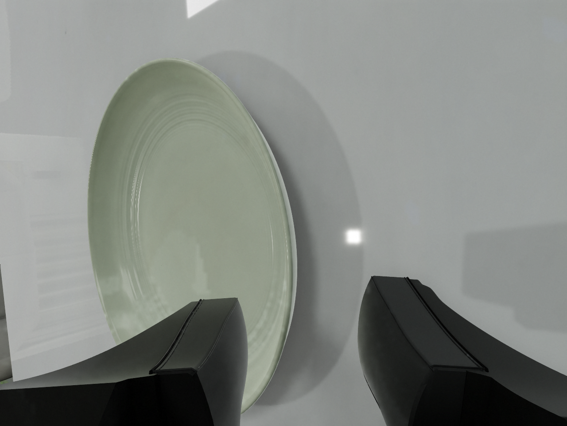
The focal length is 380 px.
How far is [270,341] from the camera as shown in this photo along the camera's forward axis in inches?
7.20

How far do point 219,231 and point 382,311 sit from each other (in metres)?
0.136

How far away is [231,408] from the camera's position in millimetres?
68

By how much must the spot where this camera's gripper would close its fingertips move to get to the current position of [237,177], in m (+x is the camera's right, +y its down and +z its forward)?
(-0.029, -0.051, 0.089)

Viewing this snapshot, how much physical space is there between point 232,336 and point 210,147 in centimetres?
14.4

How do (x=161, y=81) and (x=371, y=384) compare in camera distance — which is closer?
(x=371, y=384)

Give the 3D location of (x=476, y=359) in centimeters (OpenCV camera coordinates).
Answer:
(3.3, 2.5, 6.5)

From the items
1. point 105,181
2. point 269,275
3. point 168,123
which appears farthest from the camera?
point 105,181

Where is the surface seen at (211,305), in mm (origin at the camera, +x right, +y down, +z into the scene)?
(-18, 24, 98)

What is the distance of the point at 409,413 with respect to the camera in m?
0.063

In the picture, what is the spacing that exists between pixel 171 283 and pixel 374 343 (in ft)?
0.613

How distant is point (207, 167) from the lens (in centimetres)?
21.3

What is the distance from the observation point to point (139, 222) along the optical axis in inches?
10.63

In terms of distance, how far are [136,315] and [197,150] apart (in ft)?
0.418

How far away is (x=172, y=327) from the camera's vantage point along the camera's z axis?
83mm

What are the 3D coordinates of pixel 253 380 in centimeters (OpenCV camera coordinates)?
(-1.5, 8.0, 18.4)

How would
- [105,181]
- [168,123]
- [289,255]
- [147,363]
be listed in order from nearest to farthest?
[147,363] → [289,255] → [168,123] → [105,181]

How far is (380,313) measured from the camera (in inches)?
3.54

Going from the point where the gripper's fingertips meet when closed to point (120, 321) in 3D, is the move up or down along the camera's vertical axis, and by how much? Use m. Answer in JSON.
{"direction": "down", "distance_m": 0.042}

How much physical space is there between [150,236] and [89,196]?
0.053 metres

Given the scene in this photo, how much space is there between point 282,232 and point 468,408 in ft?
0.397

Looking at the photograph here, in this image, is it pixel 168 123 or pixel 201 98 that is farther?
pixel 168 123

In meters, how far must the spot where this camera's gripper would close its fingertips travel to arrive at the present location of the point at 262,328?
0.090

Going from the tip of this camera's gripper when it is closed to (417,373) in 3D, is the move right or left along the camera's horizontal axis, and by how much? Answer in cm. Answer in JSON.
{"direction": "right", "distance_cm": 1.7}

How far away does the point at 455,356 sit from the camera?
6.7 centimetres

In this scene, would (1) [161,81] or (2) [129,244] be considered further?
(2) [129,244]

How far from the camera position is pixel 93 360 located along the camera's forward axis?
6.5cm
